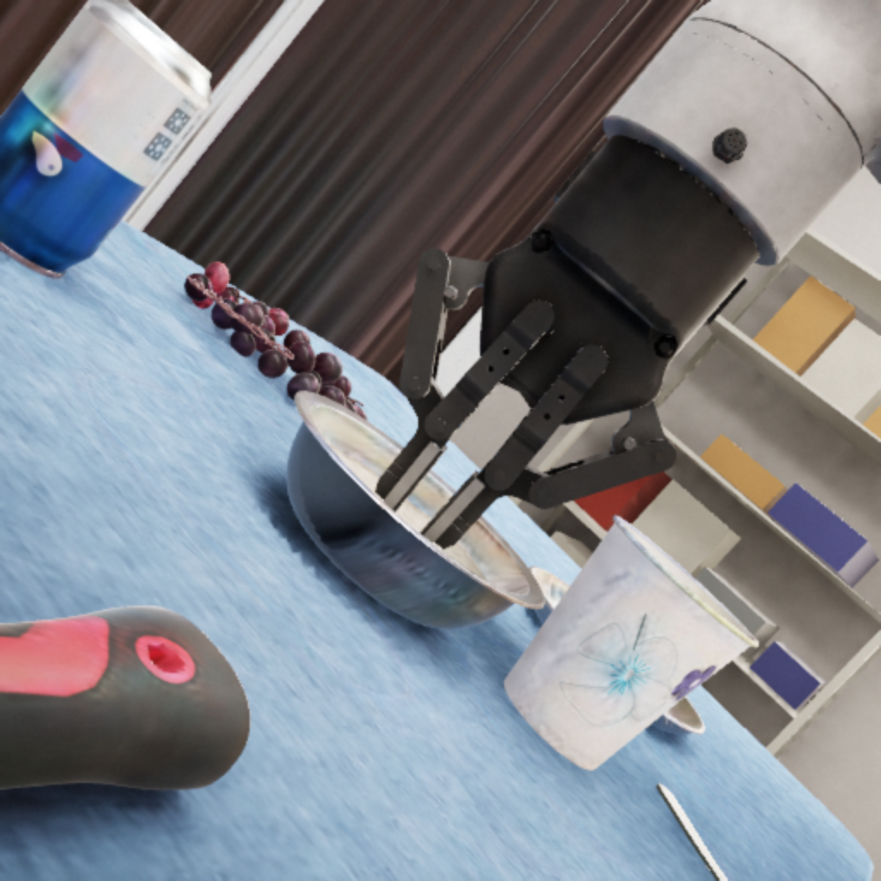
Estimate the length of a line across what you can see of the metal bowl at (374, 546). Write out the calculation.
Actual size ≈ 10.6 cm
Opposite edges: (293, 440), (495, 617)
Size in the image = √((495 - 293)² + (617 - 440)²) = 269 px
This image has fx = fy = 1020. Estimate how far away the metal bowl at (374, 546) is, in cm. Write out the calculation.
Distance = focal length · actual size / size in the image = 1020 · 10.6 / 269 = 40.2 cm
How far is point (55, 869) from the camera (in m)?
0.165
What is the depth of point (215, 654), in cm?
20.1
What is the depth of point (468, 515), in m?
0.409
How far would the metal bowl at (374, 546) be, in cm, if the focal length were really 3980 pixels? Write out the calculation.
Distance = focal length · actual size / size in the image = 3980 · 10.6 / 269 = 156.8 cm
